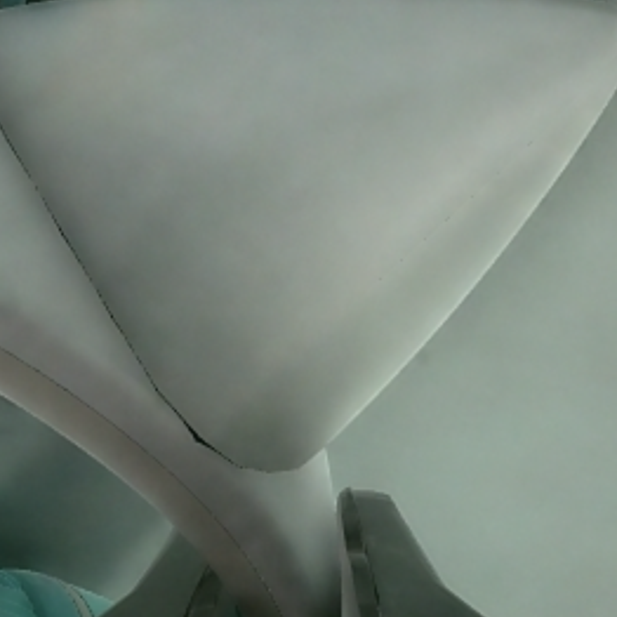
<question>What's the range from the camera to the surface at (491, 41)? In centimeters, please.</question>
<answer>About 9 centimeters.</answer>
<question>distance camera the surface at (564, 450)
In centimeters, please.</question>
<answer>About 16 centimeters.</answer>
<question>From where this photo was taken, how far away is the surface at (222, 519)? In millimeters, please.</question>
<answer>About 97 millimeters.</answer>
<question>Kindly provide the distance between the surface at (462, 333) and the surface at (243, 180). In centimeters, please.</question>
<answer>About 6 centimeters.</answer>
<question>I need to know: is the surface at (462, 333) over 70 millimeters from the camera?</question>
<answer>Yep.</answer>
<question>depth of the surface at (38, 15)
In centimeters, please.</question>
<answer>About 9 centimeters.</answer>
